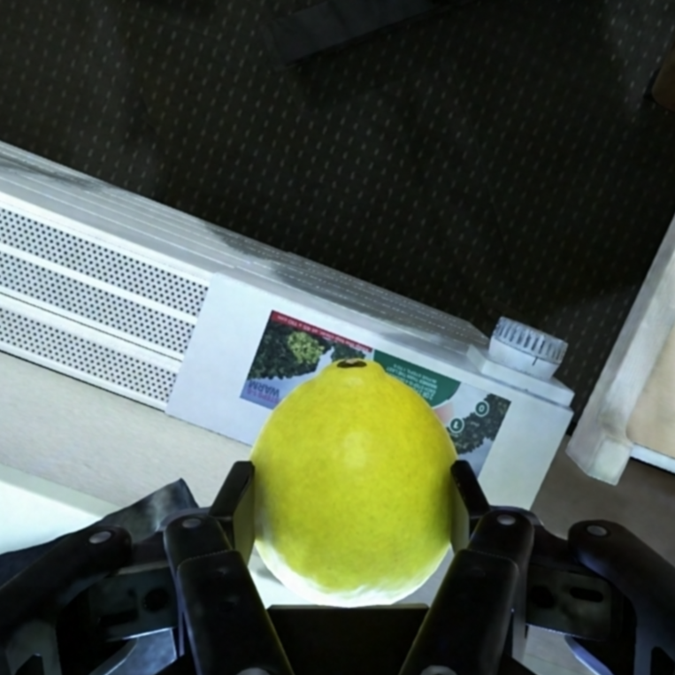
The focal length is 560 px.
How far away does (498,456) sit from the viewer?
1.470 feet

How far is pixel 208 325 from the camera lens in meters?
0.439

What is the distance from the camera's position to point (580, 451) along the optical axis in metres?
0.351

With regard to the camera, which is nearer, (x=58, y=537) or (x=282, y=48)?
(x=58, y=537)

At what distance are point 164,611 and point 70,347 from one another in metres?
0.367

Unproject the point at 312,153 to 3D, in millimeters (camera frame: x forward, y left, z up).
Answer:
(984, 43, 326)

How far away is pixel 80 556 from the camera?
11.8cm

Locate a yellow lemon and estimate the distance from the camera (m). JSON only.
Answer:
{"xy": [318, 477], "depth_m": 0.152}

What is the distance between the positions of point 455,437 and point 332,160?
674 millimetres

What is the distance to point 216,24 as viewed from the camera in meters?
0.954

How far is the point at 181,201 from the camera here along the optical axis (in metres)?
1.008

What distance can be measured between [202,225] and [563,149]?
64.0 centimetres

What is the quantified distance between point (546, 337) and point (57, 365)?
386 millimetres

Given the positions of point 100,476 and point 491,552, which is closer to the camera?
point 491,552

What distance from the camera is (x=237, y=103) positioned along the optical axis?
0.975 metres

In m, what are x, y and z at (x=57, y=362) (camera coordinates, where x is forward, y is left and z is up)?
(0.451, 0.218, -0.019)

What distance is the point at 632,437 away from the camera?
1.150ft

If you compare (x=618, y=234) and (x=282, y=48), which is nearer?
(x=282, y=48)
